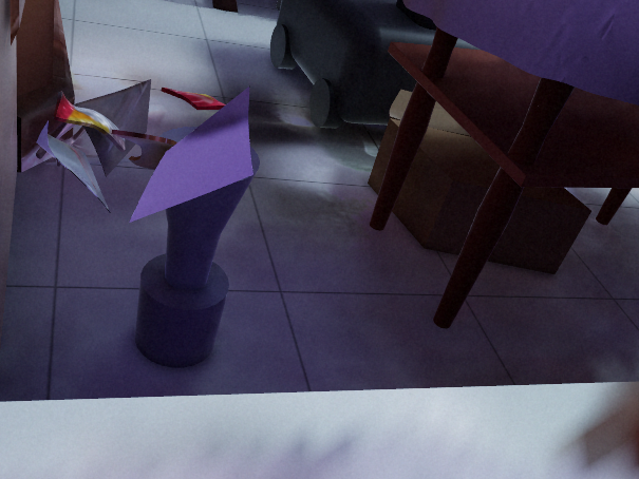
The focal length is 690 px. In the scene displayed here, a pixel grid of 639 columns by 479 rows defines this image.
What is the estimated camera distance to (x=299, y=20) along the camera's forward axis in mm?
1527

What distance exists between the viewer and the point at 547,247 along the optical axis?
1.181 metres

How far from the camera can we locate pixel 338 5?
139.1cm

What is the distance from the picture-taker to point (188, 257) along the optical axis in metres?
0.763

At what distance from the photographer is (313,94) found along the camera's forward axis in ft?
4.757

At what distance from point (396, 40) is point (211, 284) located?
0.717m

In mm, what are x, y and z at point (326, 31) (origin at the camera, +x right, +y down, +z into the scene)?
(15, -424, 1405)

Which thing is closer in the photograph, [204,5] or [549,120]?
[549,120]

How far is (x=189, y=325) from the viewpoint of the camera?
31.28 inches

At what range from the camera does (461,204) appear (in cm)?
112.7

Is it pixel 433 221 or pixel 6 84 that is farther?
pixel 433 221

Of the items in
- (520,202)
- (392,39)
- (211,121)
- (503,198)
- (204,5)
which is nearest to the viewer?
(211,121)

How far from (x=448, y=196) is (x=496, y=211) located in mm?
229

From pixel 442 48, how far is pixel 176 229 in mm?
498

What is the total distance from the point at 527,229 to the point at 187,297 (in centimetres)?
62.8

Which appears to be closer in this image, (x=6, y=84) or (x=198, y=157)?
(x=198, y=157)

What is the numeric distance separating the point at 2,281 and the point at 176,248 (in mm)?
210

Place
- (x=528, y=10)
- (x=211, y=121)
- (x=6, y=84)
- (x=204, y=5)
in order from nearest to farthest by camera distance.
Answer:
(x=211, y=121), (x=528, y=10), (x=6, y=84), (x=204, y=5)

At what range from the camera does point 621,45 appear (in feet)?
2.324

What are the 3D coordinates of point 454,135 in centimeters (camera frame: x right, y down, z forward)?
(24.4, -18.8, 124.2)

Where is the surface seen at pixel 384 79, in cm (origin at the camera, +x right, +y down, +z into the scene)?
(12.8, -31.3, 134.7)

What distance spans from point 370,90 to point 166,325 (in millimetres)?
735

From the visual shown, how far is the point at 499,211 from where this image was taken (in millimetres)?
892
